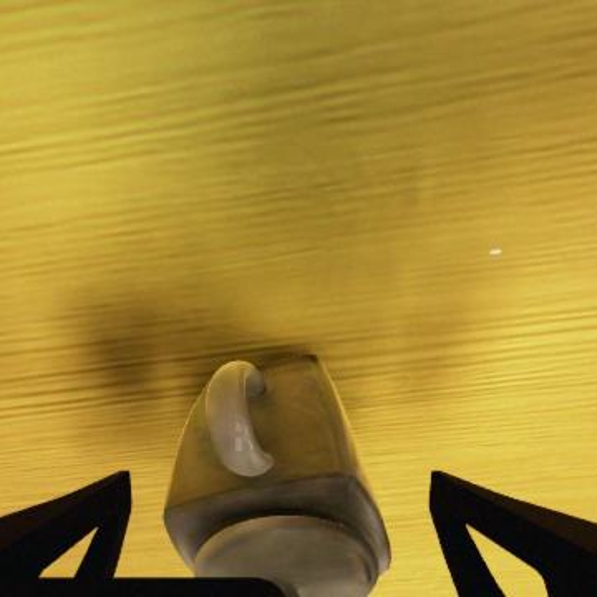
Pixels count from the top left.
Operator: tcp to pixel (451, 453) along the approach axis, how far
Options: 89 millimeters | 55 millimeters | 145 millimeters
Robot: 55 millimeters
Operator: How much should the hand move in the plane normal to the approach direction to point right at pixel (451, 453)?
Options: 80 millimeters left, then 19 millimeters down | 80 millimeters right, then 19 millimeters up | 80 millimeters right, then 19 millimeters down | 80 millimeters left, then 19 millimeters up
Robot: 80 millimeters right, then 19 millimeters down
